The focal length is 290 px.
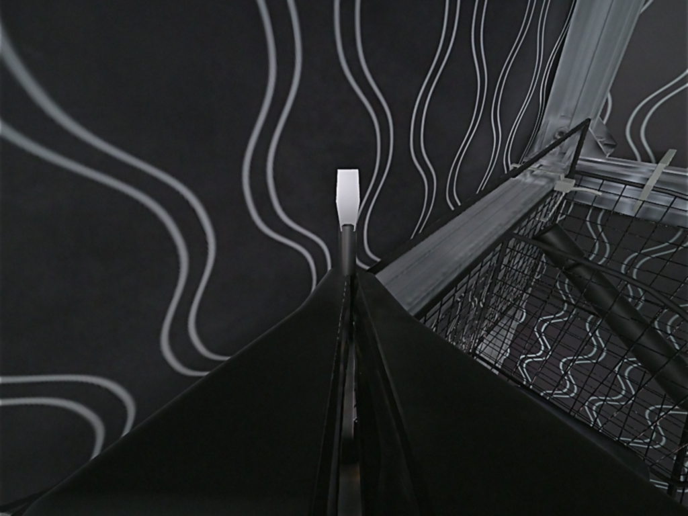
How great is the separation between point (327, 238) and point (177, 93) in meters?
0.070

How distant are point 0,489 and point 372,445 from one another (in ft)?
0.320

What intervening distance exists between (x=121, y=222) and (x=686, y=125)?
0.330 m

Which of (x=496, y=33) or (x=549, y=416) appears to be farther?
(x=496, y=33)

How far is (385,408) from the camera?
3.6 cm

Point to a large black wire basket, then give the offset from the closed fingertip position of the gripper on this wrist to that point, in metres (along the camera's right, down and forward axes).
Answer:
(478, 259), offset (0.069, -0.010, 0.055)

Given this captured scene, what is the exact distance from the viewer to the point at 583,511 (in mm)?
22

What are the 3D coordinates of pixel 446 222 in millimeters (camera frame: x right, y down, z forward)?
(42, -15, 120)

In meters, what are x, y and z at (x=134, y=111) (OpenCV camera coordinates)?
(-0.045, -0.031, 0.062)

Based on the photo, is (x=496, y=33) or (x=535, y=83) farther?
(x=535, y=83)

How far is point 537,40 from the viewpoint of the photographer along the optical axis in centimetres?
18.3

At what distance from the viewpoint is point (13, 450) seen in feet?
0.242

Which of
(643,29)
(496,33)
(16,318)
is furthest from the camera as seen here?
(643,29)

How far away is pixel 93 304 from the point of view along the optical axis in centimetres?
7.2

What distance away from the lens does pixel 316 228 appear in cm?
11.4

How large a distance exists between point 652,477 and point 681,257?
0.295 meters

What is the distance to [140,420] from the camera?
0.096 meters

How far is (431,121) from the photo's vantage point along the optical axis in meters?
0.138
